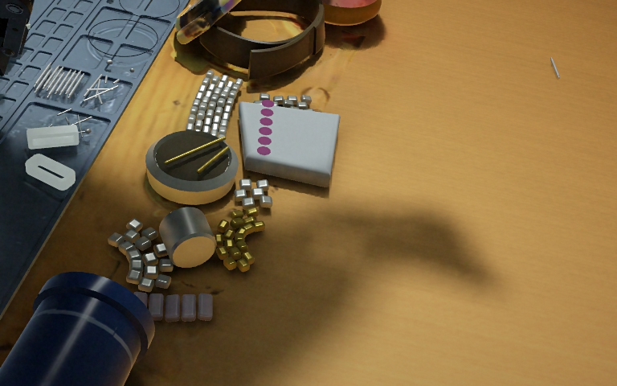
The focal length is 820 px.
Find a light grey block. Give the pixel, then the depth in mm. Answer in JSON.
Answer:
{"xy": [277, 142], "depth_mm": 351}

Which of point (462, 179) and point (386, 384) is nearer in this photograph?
point (386, 384)

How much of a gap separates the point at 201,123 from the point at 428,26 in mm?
167

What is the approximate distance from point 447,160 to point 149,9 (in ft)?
0.585

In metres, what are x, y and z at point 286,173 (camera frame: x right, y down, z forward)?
(-0.009, -0.008, 0.345)

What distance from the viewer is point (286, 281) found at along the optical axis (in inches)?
12.11

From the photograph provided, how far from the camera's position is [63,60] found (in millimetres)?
388

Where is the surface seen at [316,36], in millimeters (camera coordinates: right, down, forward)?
(4, -79, 413)

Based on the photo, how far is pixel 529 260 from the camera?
336mm

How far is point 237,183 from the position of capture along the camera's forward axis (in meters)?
0.344

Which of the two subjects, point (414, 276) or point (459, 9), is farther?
point (459, 9)

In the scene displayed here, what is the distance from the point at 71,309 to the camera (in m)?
0.239

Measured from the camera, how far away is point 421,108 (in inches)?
15.89

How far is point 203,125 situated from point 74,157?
5.8 cm

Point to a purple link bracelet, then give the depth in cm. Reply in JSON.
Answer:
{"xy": [170, 307], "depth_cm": 28.6}

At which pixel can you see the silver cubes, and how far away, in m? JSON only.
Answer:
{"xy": [243, 195], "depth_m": 0.333}

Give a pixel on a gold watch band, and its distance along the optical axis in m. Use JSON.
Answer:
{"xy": [240, 235], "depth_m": 0.314}

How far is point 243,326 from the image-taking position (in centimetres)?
28.9

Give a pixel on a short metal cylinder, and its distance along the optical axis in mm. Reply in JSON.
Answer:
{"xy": [178, 228], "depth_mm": 295}

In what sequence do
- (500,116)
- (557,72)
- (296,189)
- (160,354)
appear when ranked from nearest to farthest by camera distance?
(160,354) < (296,189) < (500,116) < (557,72)

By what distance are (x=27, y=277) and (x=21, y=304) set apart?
0.012 m

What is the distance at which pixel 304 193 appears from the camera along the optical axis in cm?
34.5
